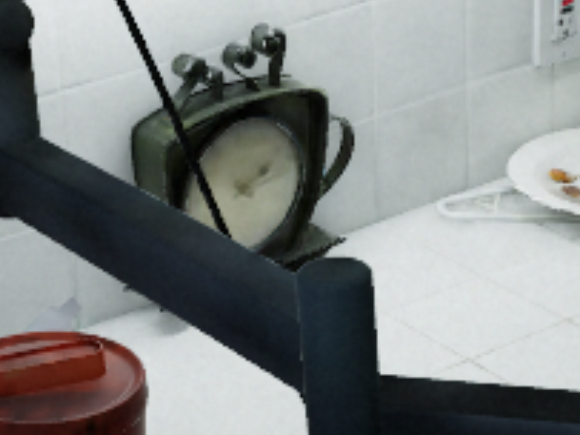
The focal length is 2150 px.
1. From where the camera is, is the white plate @ (532, 170) the more distant one compared to pixel (35, 118)? (Y/N)
Y
2. Checking: how far is the red container @ (70, 390) from my camera right now?
The distance between the lens and the red container @ (70, 390) is 1.25 meters.
3. Estimate the distance from the camera to pixel (498, 52).
The range from the camera to pixel (498, 52) is 2.07 meters.
